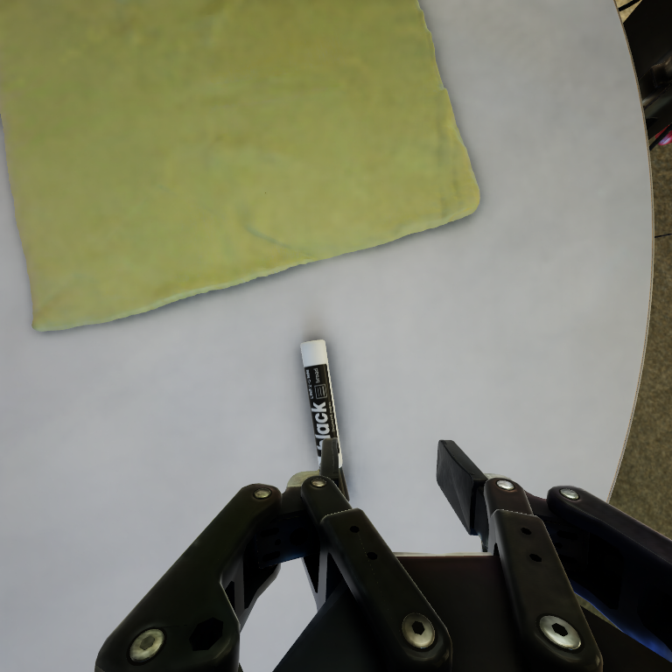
Question: Is the black marker at (x=318, y=403) or pixel (x=646, y=160) the nearer one?
Answer: In the depth comparison of the black marker at (x=318, y=403) and pixel (x=646, y=160), the closer one is the black marker at (x=318, y=403).

Question: Looking at this photo, what's the depth of pixel (x=304, y=380)?
Answer: The range from the camera to pixel (x=304, y=380) is 10.0 inches.

Question: delta depth pixel (x=419, y=162) vs pixel (x=358, y=520)?
Answer: The distance from the camera to pixel (x=419, y=162) minus the distance to pixel (x=358, y=520) comes out to 7.1 inches.

